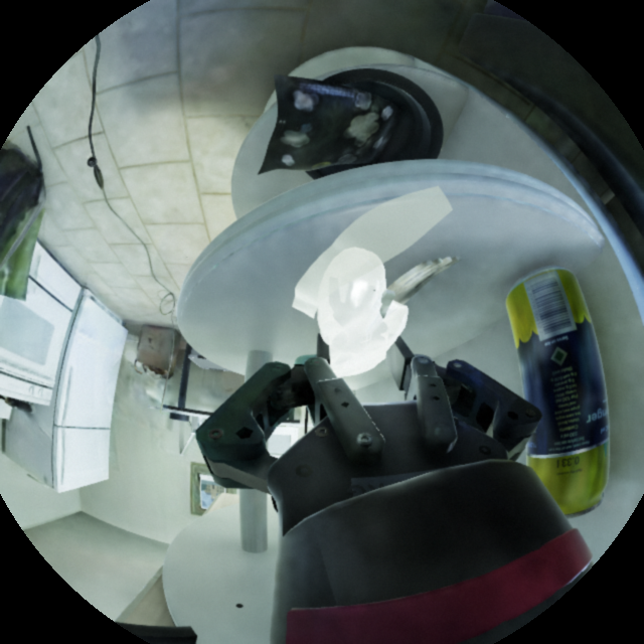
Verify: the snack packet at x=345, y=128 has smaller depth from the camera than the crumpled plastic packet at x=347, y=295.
No.

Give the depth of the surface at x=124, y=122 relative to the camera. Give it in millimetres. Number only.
406

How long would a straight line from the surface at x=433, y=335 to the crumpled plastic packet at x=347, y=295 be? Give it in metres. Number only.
0.165

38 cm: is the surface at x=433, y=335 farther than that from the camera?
No.

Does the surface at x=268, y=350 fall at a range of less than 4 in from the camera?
No.

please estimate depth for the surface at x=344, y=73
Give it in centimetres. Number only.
15.9

